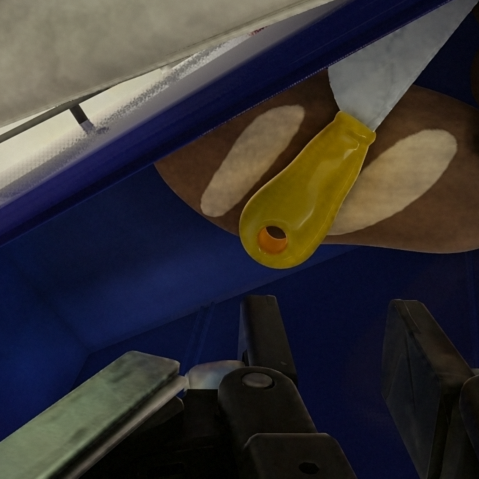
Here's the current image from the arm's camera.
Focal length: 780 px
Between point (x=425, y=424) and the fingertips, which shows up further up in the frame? The fingertips.
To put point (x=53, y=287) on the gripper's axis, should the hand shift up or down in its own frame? Down.
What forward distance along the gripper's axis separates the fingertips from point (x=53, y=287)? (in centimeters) 19.1 cm.
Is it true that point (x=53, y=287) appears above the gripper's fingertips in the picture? Yes.
